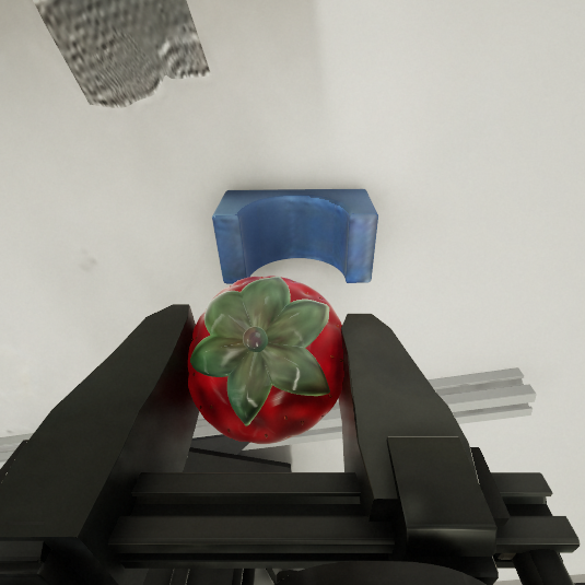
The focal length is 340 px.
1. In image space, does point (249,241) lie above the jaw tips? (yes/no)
Yes.
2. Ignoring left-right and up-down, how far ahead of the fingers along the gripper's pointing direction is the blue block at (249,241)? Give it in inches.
2 inches or so.
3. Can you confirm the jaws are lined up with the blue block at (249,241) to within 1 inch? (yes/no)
yes
